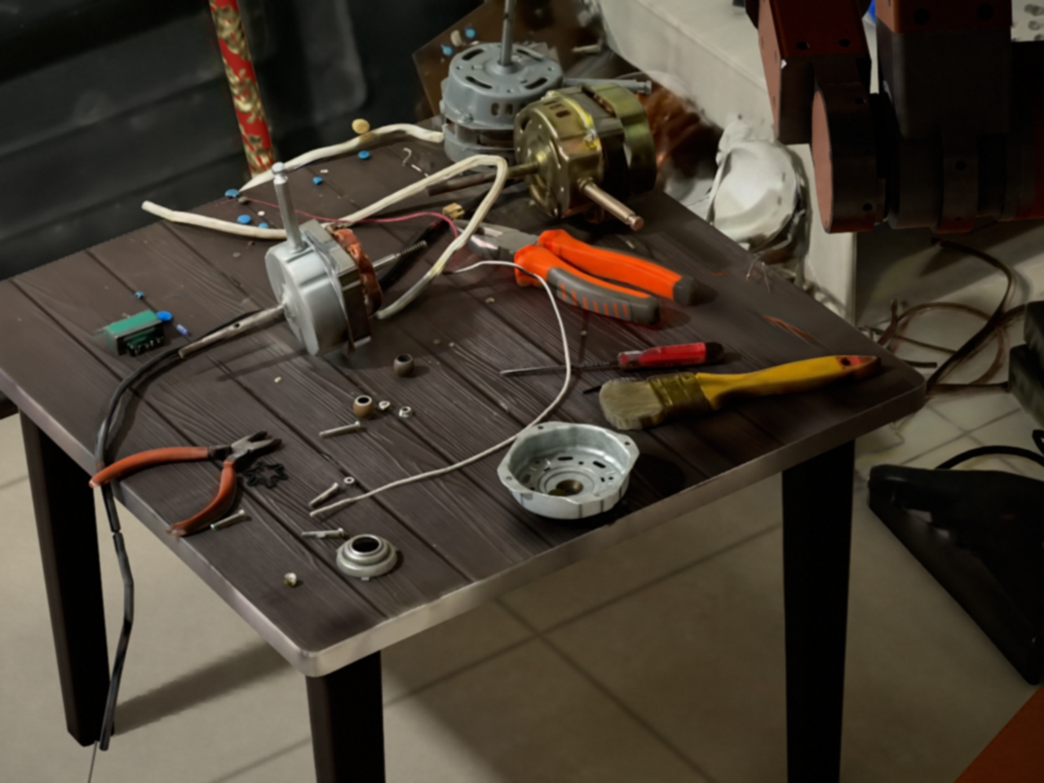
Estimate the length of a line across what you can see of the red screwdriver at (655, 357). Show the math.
Actual size ≈ 11.4 cm
Edge pixels: (570, 366), (724, 350)
Apparent size = √((724 - 570)² + (366 - 350)²) = 155 px
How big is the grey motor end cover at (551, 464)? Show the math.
Actual size ≈ 8.9 cm
Edge pixels: (509, 450), (626, 489)
Apparent size = √((626 - 509)² + (489 - 450)²) = 123 px
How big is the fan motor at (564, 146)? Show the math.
Actual size ≈ 11.9 cm
Edge pixels: (513, 139), (656, 161)
Apparent size = √((656 - 513)² + (161 - 139)²) = 145 px
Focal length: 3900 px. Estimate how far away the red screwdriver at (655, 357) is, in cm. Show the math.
Depth = focal length · actual size / apparent size = 3900 · 11.4 / 155 = 286.8 cm
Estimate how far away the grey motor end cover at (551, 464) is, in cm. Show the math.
Depth = focal length · actual size / apparent size = 3900 · 8.9 / 123 = 282.2 cm
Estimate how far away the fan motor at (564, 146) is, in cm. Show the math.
Depth = focal length · actual size / apparent size = 3900 · 11.9 / 145 = 320.1 cm
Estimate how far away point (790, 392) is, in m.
2.849
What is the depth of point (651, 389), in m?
2.839
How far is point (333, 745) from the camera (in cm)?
272.9
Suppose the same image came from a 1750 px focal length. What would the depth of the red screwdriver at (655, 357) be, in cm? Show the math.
Depth = focal length · actual size / apparent size = 1750 · 11.4 / 155 = 128.7 cm
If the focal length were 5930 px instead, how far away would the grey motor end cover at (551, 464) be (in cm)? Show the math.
Depth = focal length · actual size / apparent size = 5930 · 8.9 / 123 = 429.1 cm
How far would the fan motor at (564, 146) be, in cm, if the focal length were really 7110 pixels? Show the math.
Depth = focal length · actual size / apparent size = 7110 · 11.9 / 145 = 583.5 cm
